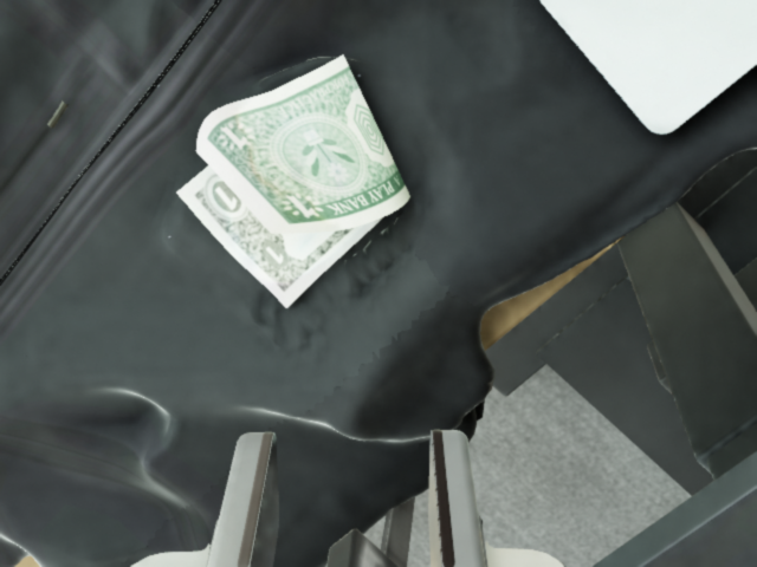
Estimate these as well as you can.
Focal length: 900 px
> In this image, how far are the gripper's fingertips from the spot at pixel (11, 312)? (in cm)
31.4
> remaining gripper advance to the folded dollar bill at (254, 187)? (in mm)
198
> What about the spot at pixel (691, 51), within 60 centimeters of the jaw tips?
Yes
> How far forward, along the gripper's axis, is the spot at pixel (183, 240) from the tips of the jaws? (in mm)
233
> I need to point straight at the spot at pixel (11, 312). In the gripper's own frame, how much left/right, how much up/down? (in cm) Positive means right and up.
[-16.9, -9.9]
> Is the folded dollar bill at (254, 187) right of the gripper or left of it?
left
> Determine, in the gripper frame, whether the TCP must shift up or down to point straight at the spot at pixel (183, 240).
down
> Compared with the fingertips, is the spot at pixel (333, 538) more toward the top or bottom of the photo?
Bottom
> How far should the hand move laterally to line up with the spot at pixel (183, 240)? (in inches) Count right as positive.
-3.2
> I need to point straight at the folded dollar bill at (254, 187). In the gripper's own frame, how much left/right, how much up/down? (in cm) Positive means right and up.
[-4.3, -1.9]
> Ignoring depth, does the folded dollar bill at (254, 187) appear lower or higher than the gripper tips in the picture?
Higher
